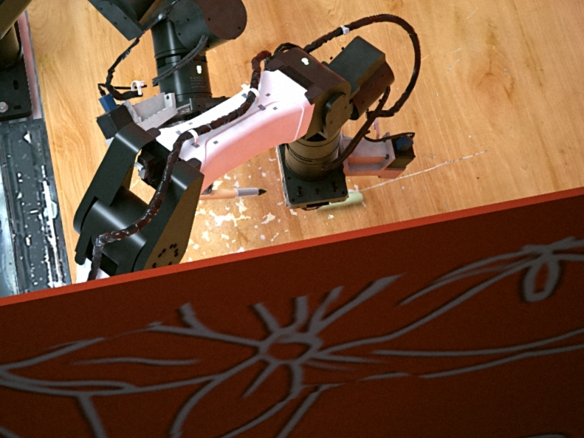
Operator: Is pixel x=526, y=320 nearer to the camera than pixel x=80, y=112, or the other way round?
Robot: pixel x=526, y=320
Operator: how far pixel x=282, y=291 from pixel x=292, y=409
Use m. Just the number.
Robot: 0.15
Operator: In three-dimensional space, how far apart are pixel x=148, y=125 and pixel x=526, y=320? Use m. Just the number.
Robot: 0.89
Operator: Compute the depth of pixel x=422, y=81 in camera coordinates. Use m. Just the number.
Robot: 2.18
